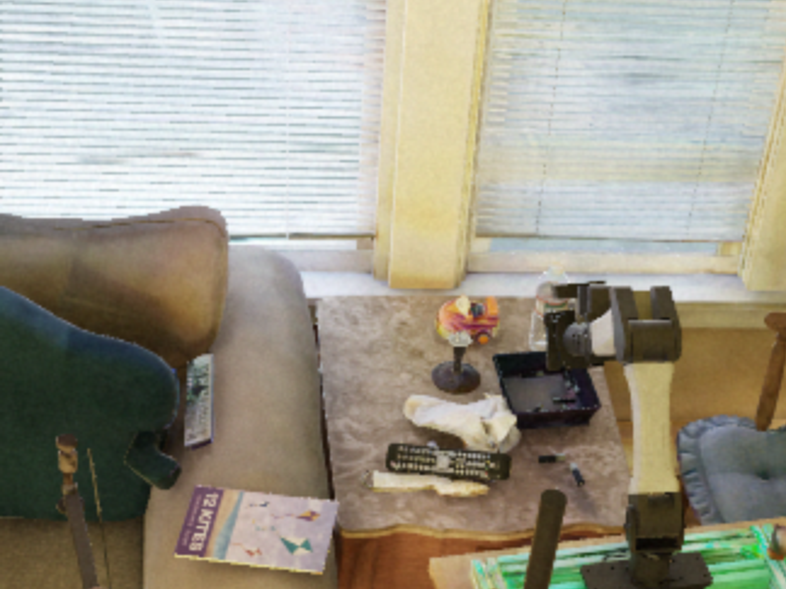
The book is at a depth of 2.83 metres.
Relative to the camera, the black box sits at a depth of 3.32 metres.
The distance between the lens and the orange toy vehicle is 3.47 metres.
